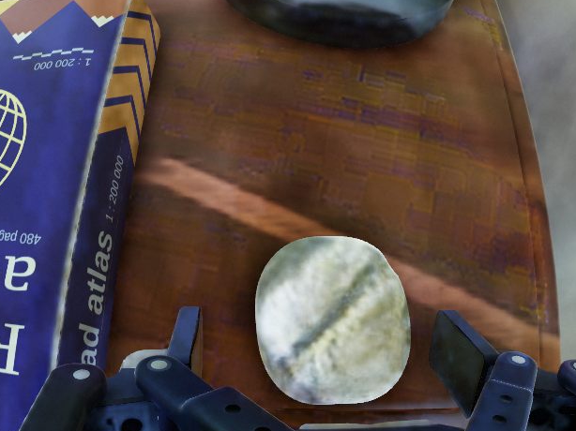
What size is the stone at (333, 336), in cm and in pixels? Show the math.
Physical size ≈ 5.7 cm
Opposite edges: (329, 236), (336, 403)
Size in the image = √((336 - 329)² + (403 - 236)²) = 167 px
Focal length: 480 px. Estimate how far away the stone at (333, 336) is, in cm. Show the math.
Distance = focal length · physical size / size in the image = 480 · 5.7 / 167 = 16.4 cm
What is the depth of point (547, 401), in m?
0.109
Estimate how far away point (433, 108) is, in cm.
21.2
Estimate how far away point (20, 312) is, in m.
0.146
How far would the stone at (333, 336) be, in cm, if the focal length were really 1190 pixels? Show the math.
Distance = focal length · physical size / size in the image = 1190 · 5.7 / 167 = 40.6 cm
